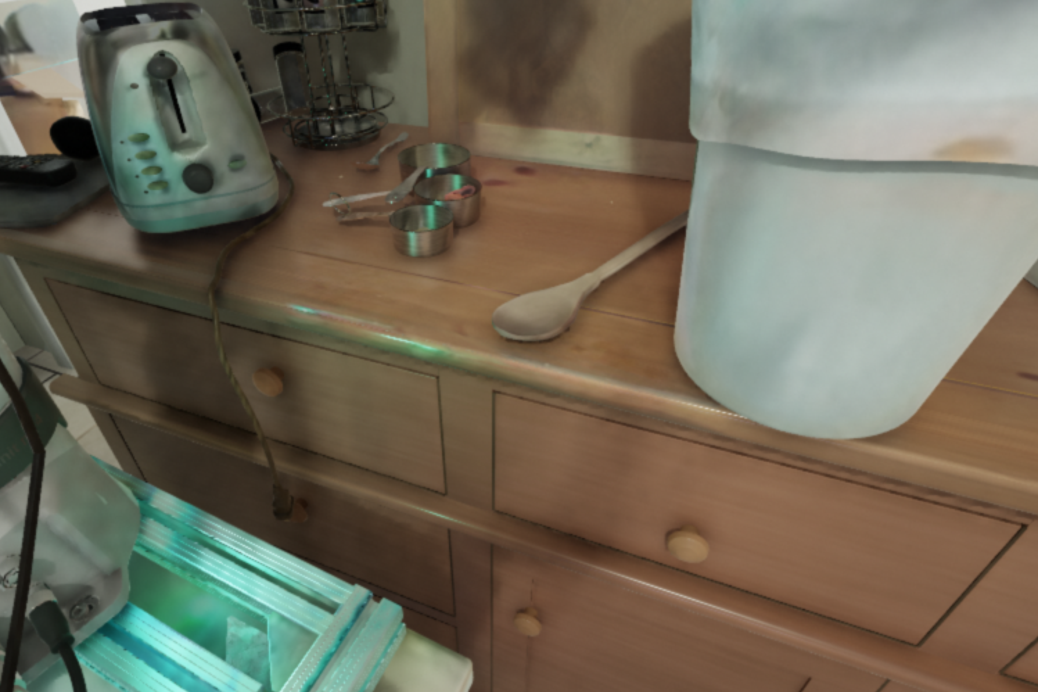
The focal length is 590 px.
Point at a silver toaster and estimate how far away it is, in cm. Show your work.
Location: (157, 61)
Endpoints: (92, 134), (249, 95)
Size in pixels = √((249 − 92)² + (134 − 95)²) = 162 px
Actual size ≈ 14.4 cm
Depth = focal length × actual size ÷ size in pixels = 590 × 14.4 ÷ 162 = 52.4 cm
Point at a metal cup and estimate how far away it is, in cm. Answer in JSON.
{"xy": [410, 168], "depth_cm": 64.5}
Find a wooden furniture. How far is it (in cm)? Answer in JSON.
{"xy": [719, 497], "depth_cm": 50.7}
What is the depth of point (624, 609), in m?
0.656
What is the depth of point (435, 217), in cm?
58.6
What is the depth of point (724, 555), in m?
0.546
